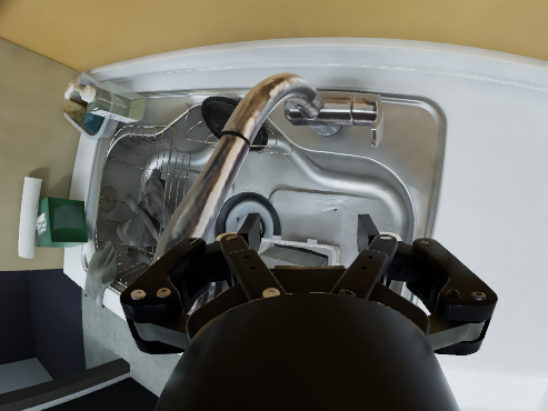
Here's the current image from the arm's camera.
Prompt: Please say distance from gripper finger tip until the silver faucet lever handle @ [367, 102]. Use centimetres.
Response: 23.3

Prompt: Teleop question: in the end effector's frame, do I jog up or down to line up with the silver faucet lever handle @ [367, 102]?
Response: up

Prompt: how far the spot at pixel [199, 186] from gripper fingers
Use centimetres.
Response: 9.4

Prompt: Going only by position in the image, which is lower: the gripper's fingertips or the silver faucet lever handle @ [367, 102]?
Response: the gripper's fingertips

